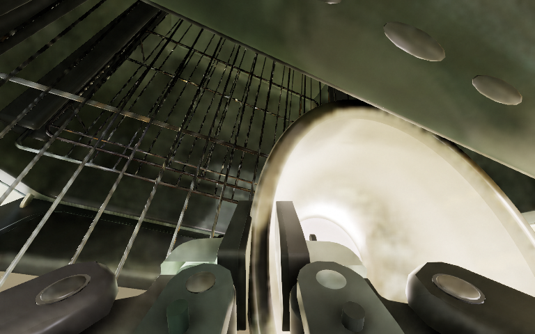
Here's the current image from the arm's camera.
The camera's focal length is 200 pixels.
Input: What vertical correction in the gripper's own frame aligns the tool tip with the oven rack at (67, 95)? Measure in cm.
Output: up by 6.6 centimeters
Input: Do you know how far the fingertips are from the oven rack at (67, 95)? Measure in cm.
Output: 21.3 centimeters
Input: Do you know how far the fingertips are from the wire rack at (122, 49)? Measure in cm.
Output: 35.2 centimeters
